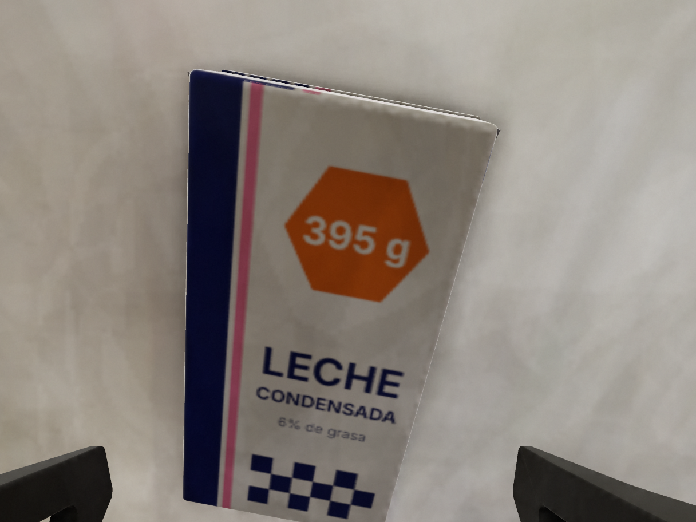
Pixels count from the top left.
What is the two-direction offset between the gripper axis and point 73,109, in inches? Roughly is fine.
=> 3in left and 3in up
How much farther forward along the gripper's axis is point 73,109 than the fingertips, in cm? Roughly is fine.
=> about 5cm
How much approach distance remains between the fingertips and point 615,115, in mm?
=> about 37mm
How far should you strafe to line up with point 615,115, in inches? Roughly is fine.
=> 3in right
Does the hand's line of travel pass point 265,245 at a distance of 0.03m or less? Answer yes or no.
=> no
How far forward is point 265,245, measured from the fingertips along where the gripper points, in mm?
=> about 8mm
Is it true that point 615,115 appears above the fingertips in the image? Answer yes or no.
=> yes
